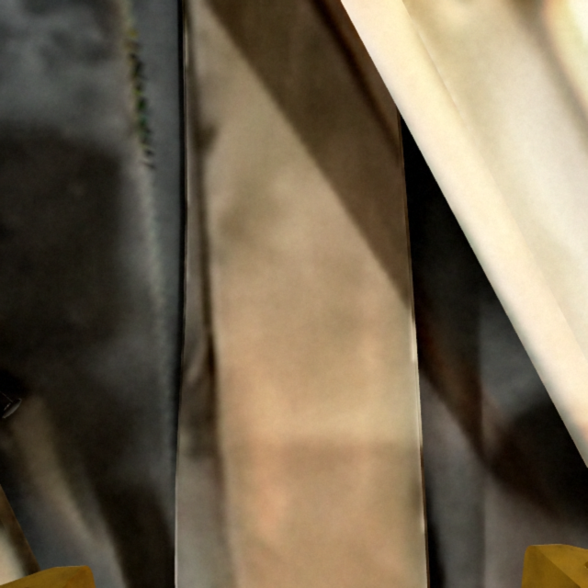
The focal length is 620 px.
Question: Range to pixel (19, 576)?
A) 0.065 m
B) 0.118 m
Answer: B) 0.118 m

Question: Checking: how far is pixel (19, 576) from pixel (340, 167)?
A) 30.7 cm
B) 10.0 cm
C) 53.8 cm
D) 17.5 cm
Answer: B) 10.0 cm

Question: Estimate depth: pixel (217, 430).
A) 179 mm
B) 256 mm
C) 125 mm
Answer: C) 125 mm

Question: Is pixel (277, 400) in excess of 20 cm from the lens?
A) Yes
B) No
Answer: B) No

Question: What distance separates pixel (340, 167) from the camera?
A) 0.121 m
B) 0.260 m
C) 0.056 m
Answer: A) 0.121 m

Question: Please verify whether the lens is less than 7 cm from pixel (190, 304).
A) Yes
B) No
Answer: B) No

